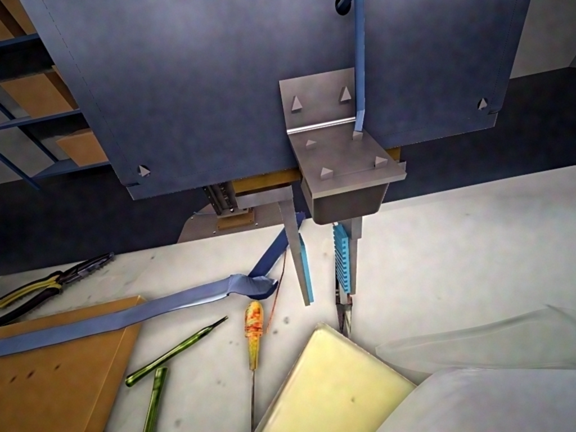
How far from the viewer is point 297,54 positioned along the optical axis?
0.07m

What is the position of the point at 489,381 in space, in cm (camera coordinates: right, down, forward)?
(14.0, 11.4, 13.7)

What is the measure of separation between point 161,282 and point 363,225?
0.30m

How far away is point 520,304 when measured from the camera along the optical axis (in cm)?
18.8

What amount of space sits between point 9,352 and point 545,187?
2.285 feet

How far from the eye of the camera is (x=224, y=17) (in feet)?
0.20

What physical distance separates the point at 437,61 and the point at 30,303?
480 mm

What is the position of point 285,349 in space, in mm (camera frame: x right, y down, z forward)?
(-2, 129, 192)

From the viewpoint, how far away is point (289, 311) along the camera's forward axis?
0.713ft

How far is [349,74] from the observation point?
0.07 metres

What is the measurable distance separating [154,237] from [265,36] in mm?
1842

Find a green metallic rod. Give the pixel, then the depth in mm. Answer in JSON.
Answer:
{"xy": [133, 380], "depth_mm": 185}

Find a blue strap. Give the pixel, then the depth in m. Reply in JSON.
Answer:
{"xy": [118, 320], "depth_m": 0.217}

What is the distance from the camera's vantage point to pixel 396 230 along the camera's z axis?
0.27m

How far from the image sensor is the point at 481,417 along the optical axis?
116mm

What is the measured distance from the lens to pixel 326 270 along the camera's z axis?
246 mm

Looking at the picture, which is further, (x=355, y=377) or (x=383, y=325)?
(x=383, y=325)

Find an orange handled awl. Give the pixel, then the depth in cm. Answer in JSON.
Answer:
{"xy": [251, 326], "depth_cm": 19.5}

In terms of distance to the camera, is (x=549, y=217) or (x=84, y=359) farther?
(x=549, y=217)

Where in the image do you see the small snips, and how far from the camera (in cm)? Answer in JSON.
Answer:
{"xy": [340, 310], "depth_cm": 20.7}

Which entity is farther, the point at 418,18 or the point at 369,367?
the point at 369,367
